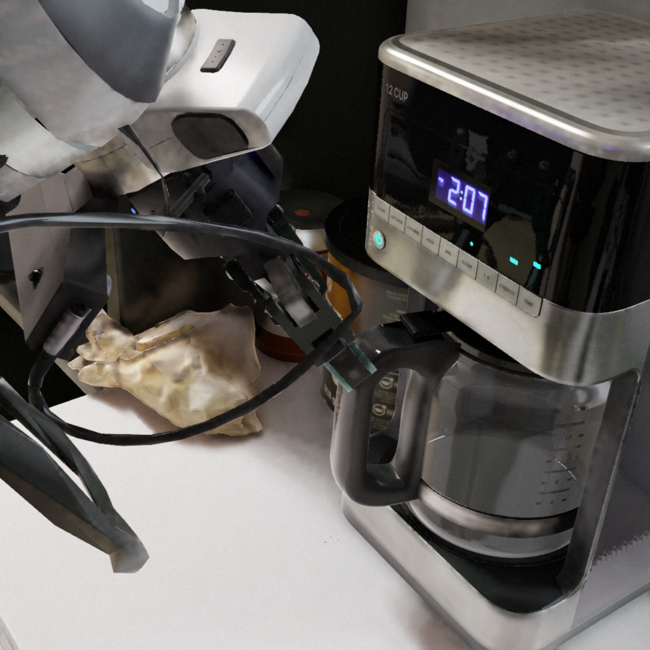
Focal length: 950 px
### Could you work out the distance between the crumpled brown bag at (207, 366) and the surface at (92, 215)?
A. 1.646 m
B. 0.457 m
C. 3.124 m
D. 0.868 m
B. 0.457 m

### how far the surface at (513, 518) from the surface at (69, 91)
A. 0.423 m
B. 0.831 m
A. 0.423 m

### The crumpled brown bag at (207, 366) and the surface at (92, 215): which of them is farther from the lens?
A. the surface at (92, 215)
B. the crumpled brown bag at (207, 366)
B. the crumpled brown bag at (207, 366)

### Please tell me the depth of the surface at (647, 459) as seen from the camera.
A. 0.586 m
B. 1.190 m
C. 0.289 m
A. 0.586 m

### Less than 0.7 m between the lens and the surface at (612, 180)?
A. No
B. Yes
B. Yes

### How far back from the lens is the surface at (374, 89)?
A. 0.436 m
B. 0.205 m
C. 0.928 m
C. 0.928 m

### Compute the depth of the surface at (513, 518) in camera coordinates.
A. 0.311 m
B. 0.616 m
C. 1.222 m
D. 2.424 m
B. 0.616 m

